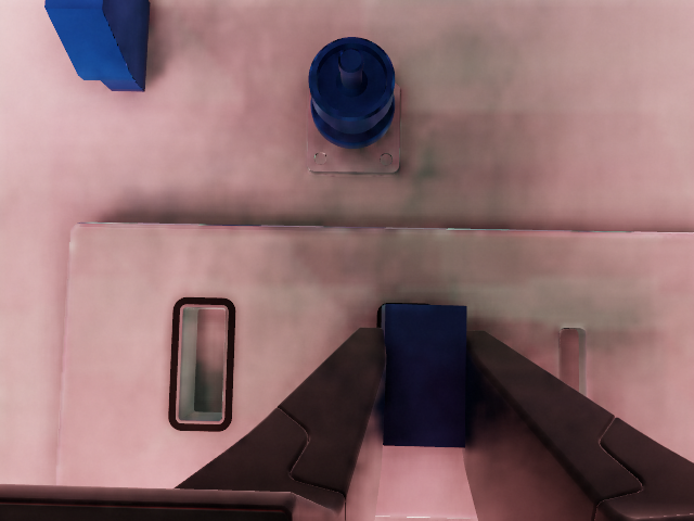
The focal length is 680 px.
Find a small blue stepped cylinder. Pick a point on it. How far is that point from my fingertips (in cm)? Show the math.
Where the fingertips would meet: pixel (413, 359), depth ≈ 11.1 cm
Small blue stepped cylinder: pixel (349, 116), depth ≈ 10.2 cm
Ahead = object depth - fingertip depth = 10.2 - 11.1 = -0.9 cm
Right of the fingertips ≈ -1.0 cm
Down from the fingertips ≈ -3.8 cm
Distance = √(ahead² + right² + down²) = √((-0.9)² + (-1.0)² + (-3.8)²) = 4.0 cm
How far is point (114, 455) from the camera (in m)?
0.116
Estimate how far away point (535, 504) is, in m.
0.073
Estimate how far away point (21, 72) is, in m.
0.132
